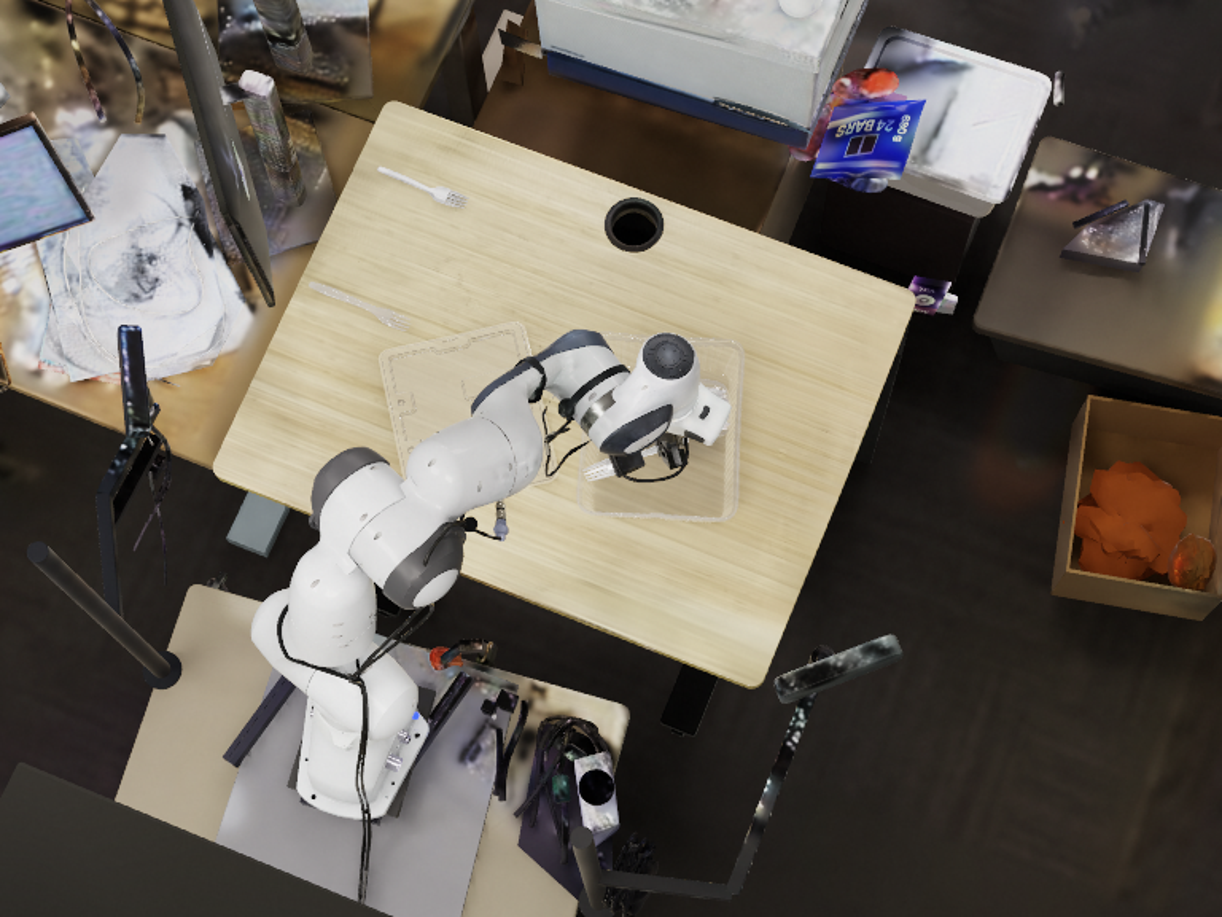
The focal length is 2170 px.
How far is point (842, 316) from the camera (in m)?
3.361
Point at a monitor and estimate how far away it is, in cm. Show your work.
Position in the image: (288, 172)
Edge pixels: (197, 159), (314, 127)
Size in pixels = √((314 − 197)² + (159 − 127)²) = 121 px
Actual size ≈ 20.4 cm
Distance = focal length × actual size ÷ size in pixels = 2170 × 20.4 ÷ 121 = 365.9 cm
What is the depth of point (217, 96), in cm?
319.7
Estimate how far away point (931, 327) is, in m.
4.312
